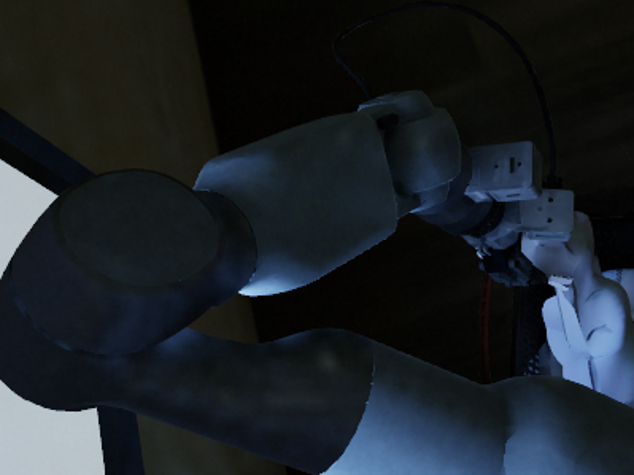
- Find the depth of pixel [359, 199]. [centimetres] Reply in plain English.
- It's roughly 73.3 centimeters from the lens.
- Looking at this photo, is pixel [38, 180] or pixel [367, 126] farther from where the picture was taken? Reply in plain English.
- Pixel [38, 180].
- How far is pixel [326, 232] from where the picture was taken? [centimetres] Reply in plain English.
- Maybe 69.9 centimeters.
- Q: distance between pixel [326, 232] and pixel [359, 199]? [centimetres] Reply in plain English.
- The distance is about 4.8 centimeters.
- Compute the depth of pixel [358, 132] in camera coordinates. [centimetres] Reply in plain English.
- Estimated at 74.2 centimeters.
